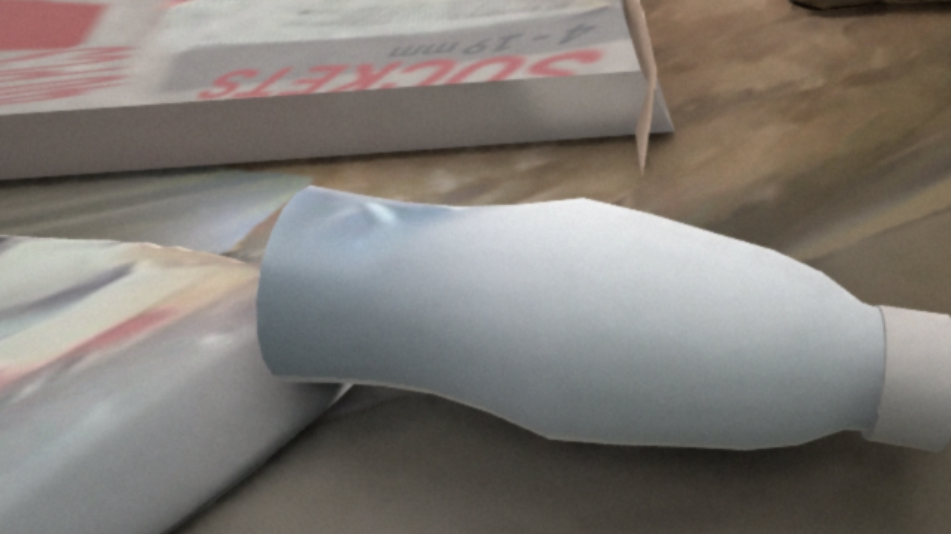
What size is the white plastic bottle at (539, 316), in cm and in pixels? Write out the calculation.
Physical span ≈ 13.8 cm
Opposite edges: (257, 294), (885, 343)
Apparent span = √((885 − 257)² + (343 − 294)²) = 630 px
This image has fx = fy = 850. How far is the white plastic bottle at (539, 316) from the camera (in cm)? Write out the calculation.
Distance = focal length × physical span ÷ apparent span = 850 × 13.8 ÷ 630 = 18.6 cm
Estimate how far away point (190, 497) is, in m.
0.200
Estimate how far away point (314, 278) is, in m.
0.192
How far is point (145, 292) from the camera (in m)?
0.237
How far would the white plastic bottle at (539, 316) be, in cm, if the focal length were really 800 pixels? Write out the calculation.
Distance = focal length × physical span ÷ apparent span = 800 × 13.8 ÷ 630 = 17.5 cm
